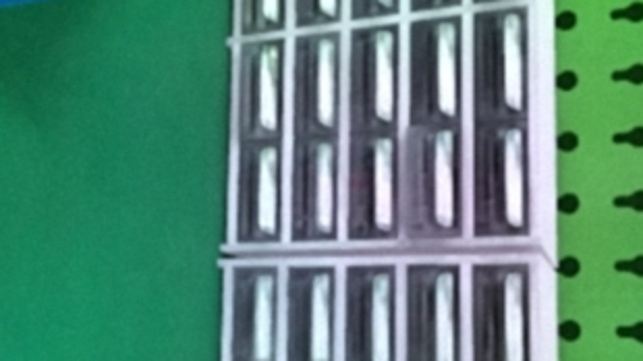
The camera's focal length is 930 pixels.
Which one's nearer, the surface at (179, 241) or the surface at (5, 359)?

The surface at (5, 359)

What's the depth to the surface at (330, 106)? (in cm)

Around 68.9 cm

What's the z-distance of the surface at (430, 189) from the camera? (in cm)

Around 64.8 cm

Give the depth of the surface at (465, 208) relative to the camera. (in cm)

Around 64.8 cm

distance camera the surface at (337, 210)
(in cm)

Around 67.4 cm

